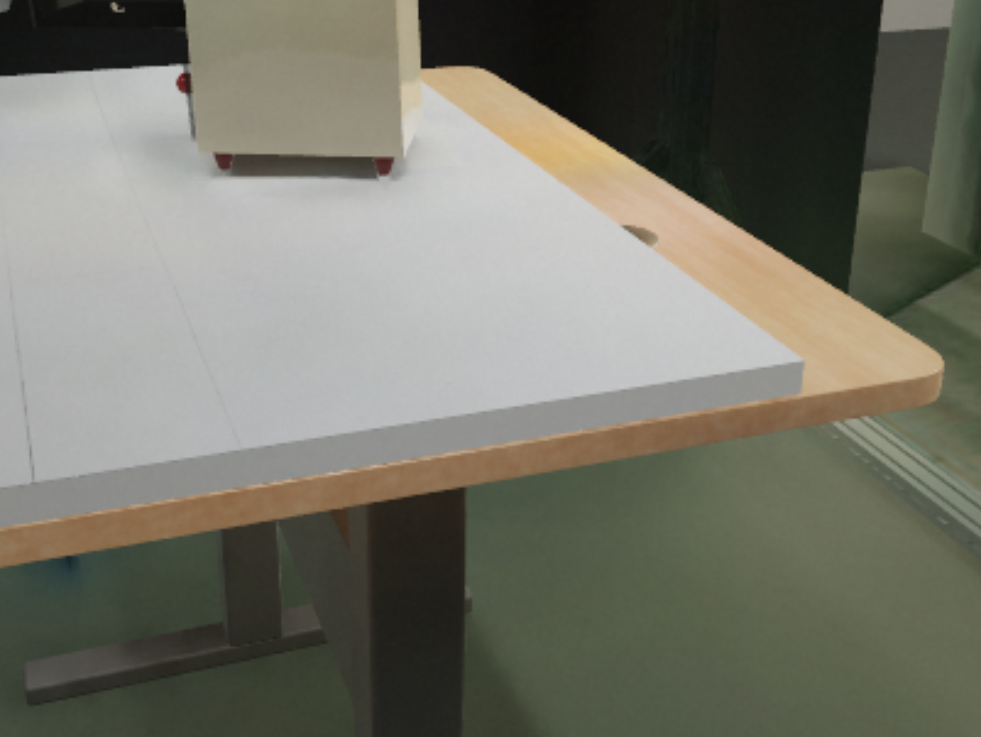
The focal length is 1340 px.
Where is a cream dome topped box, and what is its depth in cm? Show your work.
Position in the image: (282, 20)
Opposite edges: (29, 21), (418, 3)
Size in the image = √((418 − 29)² + (21 − 3)²) = 389 px
Actual size ≈ 28.3 cm
Distance from the camera = focal length × actual size / size in the image = 1340 × 28.3 / 389 = 97.5 cm
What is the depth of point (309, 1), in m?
0.95
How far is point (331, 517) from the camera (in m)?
0.94
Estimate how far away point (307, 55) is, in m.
0.97
